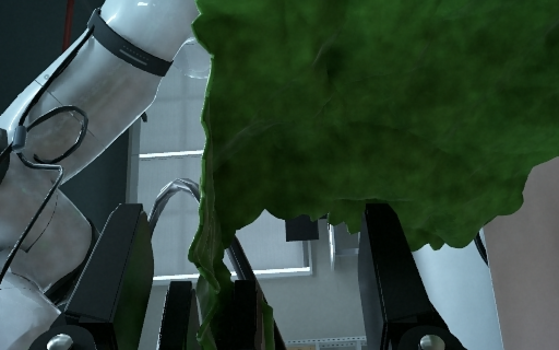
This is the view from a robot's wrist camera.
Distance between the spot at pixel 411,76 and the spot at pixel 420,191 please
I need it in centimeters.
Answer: 3.9 centimeters
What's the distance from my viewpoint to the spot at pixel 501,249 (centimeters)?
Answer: 77.4 centimeters
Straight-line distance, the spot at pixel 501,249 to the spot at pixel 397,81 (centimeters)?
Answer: 66.5 centimeters
